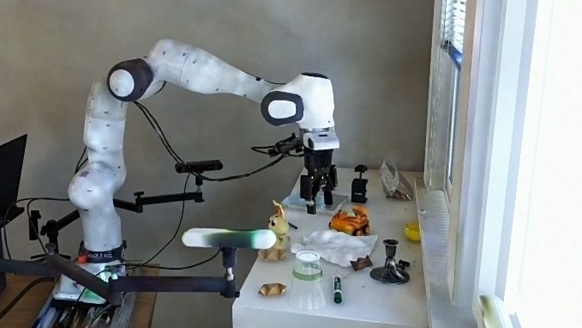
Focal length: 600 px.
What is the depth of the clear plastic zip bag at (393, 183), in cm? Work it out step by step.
Actual span: about 14.1 cm
Edges: (380, 166), (406, 200)
Span in the image = sqrt((406 - 380)^2 + (200 - 166)^2) = 43 px
Distance = focal length * actual span / span in the image = 600 * 14.1 / 43 = 196.7 cm
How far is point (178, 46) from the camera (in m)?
1.524
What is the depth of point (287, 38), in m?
2.334
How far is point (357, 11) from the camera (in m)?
2.244
